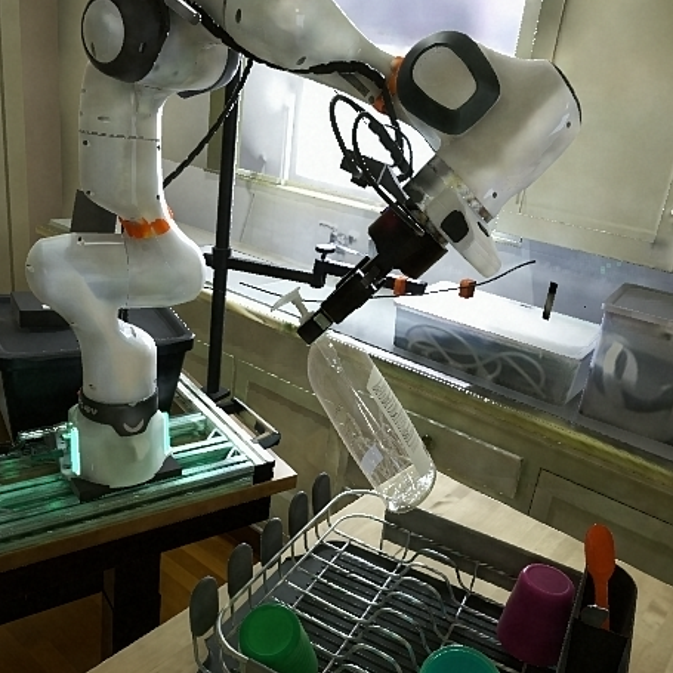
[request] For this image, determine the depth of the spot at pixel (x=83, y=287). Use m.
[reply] Approximately 0.917 m.
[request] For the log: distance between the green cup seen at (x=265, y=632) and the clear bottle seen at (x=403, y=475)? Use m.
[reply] Approximately 0.209 m.
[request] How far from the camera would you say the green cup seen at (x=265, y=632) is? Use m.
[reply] Approximately 0.592 m.
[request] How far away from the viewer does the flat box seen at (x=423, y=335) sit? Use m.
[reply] Approximately 1.669 m.
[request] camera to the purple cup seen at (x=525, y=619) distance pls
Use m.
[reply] Approximately 0.694 m.
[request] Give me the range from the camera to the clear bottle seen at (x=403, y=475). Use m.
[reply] Approximately 0.699 m.
